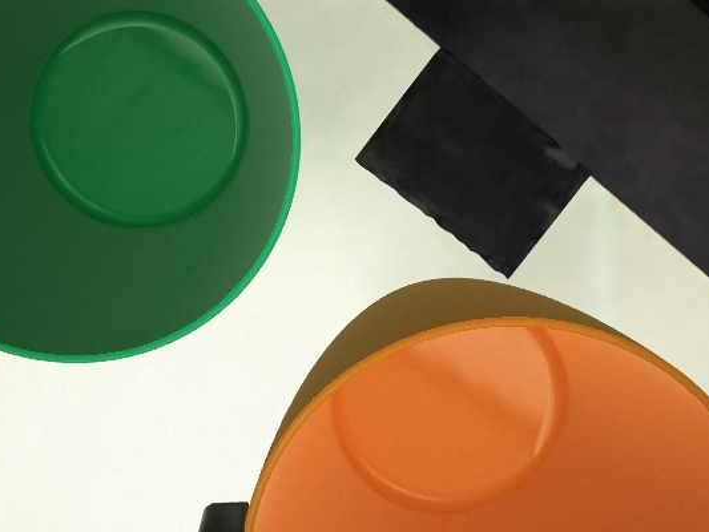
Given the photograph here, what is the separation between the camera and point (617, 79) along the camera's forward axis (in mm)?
1030

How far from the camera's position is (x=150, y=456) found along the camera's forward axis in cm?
26.3

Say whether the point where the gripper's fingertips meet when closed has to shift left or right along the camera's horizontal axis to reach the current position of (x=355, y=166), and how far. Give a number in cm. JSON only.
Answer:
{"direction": "left", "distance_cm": 2.1}

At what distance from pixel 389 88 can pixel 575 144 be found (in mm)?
824

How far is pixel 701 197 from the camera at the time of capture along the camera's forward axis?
41.59 inches

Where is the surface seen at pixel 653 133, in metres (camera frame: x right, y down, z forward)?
(0.310, -0.137, 1.042)

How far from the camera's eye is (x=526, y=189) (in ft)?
0.837

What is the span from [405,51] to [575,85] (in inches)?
32.31

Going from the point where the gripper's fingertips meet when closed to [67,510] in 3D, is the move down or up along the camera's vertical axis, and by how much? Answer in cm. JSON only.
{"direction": "down", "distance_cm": 2.1}

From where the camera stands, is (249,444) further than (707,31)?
No

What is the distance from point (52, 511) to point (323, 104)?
0.420 feet

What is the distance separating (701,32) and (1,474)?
0.933 metres

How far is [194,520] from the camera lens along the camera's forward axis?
0.266 meters

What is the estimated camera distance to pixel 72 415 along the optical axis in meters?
0.260

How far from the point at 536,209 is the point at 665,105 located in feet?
2.762

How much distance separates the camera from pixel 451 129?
25.2 centimetres

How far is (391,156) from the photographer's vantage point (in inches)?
9.92

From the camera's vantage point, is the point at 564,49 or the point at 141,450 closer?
the point at 141,450

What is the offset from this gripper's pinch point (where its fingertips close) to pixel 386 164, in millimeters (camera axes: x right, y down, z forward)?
(-13, -69, 84)

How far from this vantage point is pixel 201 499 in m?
0.265

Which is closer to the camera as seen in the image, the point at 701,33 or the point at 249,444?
the point at 249,444

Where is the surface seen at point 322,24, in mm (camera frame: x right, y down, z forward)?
(-8, -59, 246)

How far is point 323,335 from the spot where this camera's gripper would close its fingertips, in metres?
0.099

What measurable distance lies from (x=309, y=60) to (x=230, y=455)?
104 mm

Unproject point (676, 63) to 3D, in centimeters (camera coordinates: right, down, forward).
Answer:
(33.0, -20.8, 103.1)
